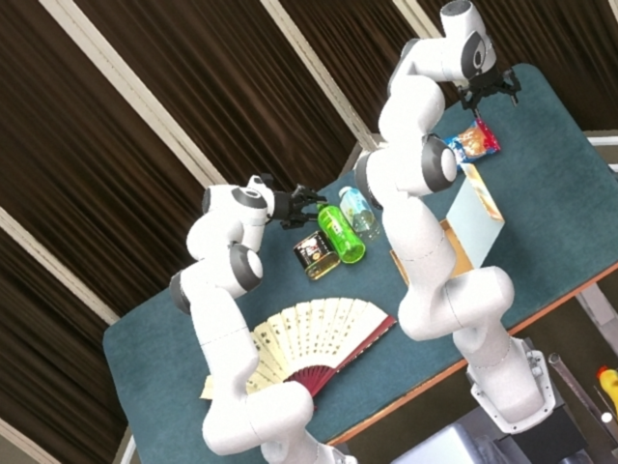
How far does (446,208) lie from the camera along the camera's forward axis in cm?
372.3

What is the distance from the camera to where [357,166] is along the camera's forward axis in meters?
3.019

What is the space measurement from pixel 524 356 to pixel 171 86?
1268mm

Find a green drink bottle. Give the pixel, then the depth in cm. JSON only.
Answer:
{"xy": [346, 235], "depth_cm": 373.8}

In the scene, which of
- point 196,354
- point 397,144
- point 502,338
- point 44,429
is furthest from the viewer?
point 44,429

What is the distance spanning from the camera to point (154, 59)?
3.872m

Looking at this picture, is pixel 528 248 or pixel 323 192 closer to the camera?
pixel 528 248

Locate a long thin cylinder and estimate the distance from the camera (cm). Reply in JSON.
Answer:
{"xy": [560, 366], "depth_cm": 351.2}

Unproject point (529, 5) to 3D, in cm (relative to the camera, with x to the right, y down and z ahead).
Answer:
(57.4, -59.0, 380.5)

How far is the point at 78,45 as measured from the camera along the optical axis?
371.7cm

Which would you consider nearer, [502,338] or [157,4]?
[502,338]

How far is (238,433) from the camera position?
3159 mm

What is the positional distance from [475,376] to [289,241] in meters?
0.793

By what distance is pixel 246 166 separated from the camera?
4.256m

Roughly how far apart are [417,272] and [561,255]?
0.612 metres

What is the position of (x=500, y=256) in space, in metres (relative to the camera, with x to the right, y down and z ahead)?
(0.468, 0.060, 3.568)

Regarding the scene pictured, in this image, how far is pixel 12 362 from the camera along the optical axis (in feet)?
13.188

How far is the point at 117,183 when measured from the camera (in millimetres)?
4068

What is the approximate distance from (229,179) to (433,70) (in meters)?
1.092

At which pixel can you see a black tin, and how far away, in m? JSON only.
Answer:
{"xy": [324, 260], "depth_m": 3.760}
